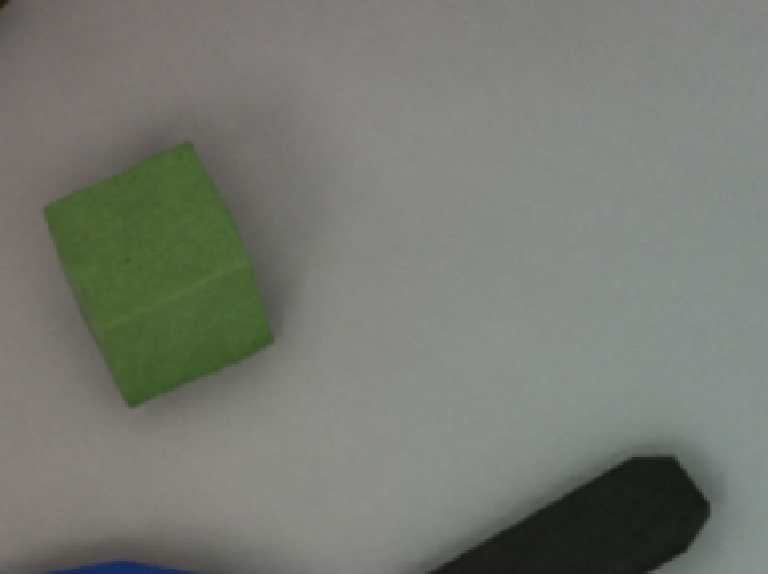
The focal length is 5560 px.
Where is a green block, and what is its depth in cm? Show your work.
Location: (195, 293)
Endpoints: (114, 175), (206, 374)
Apparent size = sqrt((206 - 114)^2 + (374 - 175)^2) = 219 px
True size: about 4.6 cm
Depth = focal length * true size / apparent size = 5560 * 4.6 / 219 = 116.8 cm
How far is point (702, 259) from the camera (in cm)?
117.9
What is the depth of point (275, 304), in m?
1.18
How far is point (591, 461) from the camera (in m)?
1.16
